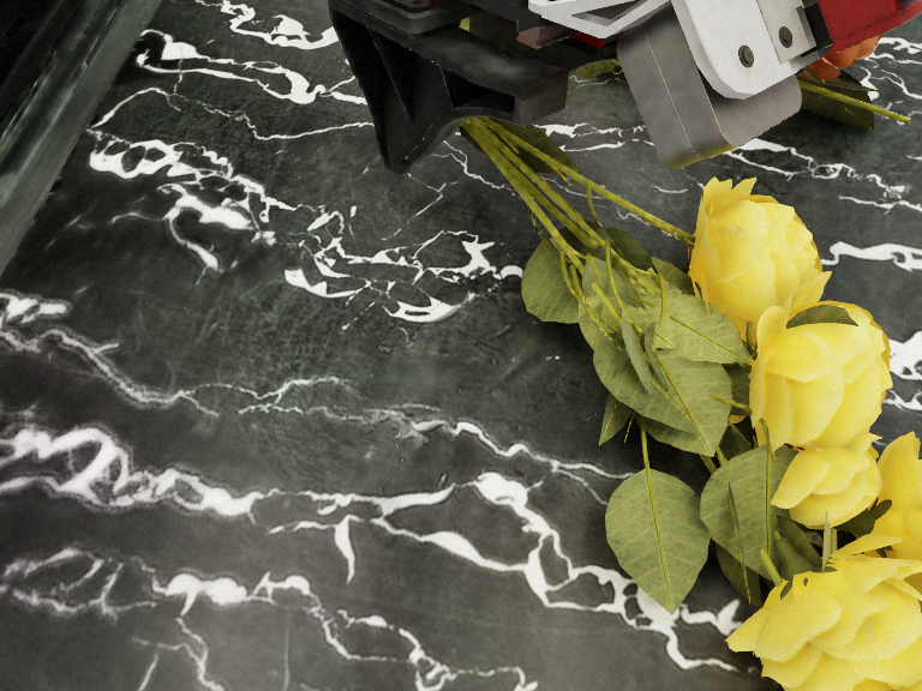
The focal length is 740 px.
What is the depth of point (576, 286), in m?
0.293
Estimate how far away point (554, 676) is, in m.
0.265
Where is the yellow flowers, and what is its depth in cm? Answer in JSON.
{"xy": [832, 611], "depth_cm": 22.3}
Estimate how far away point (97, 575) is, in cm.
28.0
